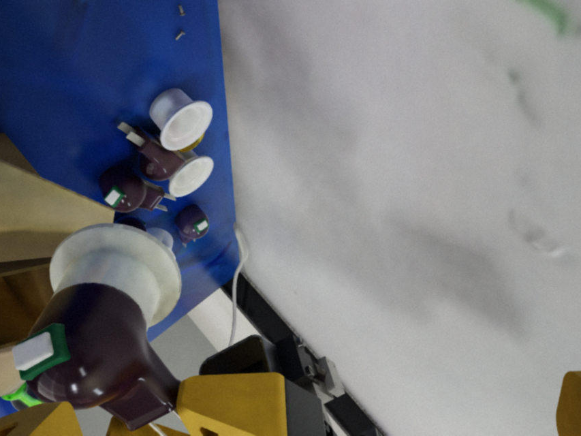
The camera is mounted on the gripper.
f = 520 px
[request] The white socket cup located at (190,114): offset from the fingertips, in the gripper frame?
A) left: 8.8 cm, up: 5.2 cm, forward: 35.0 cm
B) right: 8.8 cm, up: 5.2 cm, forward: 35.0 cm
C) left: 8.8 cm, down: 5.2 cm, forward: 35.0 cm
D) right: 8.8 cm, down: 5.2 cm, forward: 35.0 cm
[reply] C
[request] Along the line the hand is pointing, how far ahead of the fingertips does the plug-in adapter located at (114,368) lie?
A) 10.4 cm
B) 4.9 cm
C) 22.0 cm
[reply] B
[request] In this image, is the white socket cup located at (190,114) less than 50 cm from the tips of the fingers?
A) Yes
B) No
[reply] A
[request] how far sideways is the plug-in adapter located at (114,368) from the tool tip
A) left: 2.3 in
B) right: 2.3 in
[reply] A
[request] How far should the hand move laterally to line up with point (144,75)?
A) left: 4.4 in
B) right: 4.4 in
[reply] A
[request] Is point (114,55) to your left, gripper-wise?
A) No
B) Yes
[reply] B
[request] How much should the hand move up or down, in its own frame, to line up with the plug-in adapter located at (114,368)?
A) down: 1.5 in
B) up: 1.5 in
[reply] A
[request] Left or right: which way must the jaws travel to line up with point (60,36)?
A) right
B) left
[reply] B
